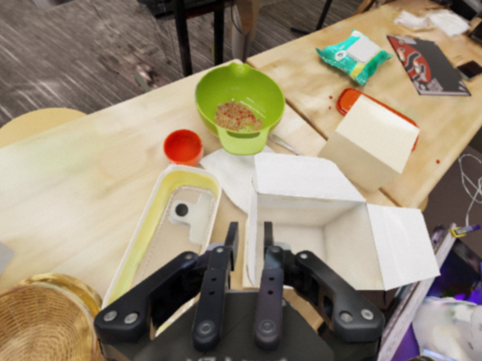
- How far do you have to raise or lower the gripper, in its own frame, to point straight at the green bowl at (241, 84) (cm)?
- You'd move 14.4 cm up.
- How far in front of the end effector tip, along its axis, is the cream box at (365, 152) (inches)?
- Roughly 10.5 in.
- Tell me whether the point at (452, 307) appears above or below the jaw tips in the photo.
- The point at (452, 307) appears below the jaw tips in the photo.
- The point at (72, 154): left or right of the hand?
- Going by the photo, left.
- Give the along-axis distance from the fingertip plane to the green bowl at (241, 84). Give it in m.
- 0.406 m.
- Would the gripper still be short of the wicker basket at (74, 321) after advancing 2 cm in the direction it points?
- yes
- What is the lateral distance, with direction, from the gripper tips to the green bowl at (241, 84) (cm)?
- I'd say 4.5 cm left.
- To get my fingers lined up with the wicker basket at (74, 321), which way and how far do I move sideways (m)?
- Close to 0.235 m left.
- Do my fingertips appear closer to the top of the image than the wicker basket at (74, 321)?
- Yes.
